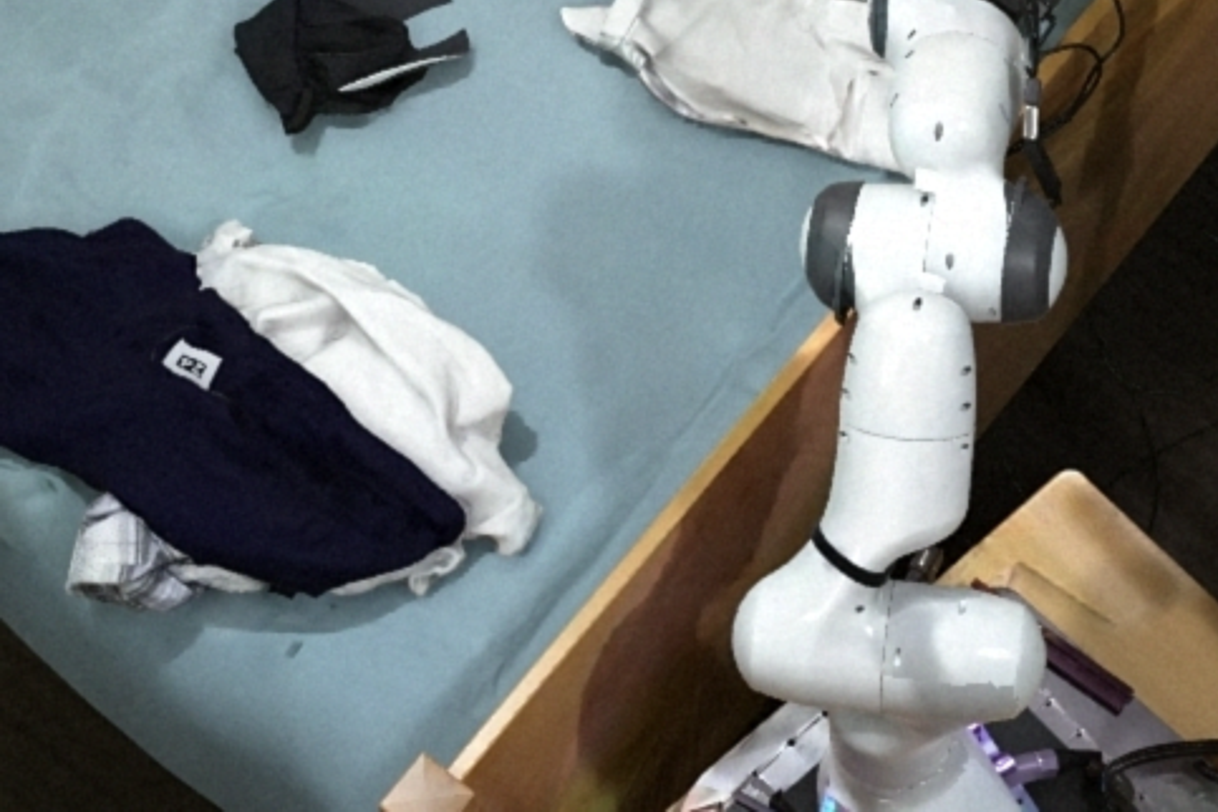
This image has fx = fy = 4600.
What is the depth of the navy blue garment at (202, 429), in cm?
412.1
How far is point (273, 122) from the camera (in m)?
4.444
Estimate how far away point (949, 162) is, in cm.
377.2
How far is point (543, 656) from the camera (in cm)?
398.0
